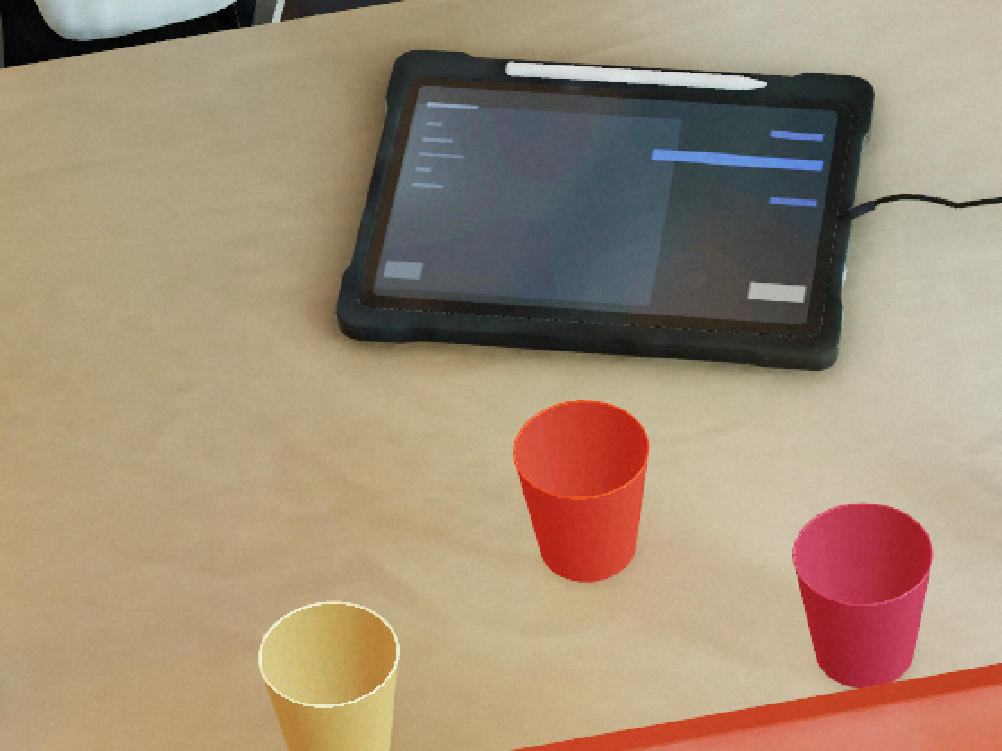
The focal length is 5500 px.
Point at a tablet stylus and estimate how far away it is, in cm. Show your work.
Position in the image: (515, 70)
Endpoints: (507, 68), (766, 84)
Size in the image = sqrt((766 - 507)**2 + (84 - 68)**2) = 259 px
True size ~ 16.6 cm
Depth = focal length * true size / size in the image = 5500 * 16.6 / 259 = 352.5 cm
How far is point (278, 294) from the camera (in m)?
3.417
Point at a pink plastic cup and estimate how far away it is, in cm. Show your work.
Position in the image: (845, 576)
Endpoints: (805, 608), (928, 579)
Size in the image = sqrt((928 - 805)**2 + (608 - 579)**2) = 126 px
True size ~ 7.3 cm
Depth = focal length * true size / size in the image = 5500 * 7.3 / 126 = 318.7 cm
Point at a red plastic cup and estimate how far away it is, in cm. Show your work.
Position in the image: (579, 448)
Endpoints: (580, 399), (580, 582)
Size in the image = 582 - 399 = 183 px
True size ~ 10.7 cm
Depth = focal length * true size / size in the image = 5500 * 10.7 / 183 = 321.6 cm
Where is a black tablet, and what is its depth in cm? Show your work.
Position in the image: (694, 246)
Endpoints: (367, 192), (853, 224)
Size in the image = sqrt((853 - 367)**2 + (224 - 192)**2) = 487 px
True size ~ 30.5 cm
Depth = focal length * true size / size in the image = 5500 * 30.5 / 487 = 344.5 cm
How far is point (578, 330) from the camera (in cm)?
335.0
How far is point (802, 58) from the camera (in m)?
3.532
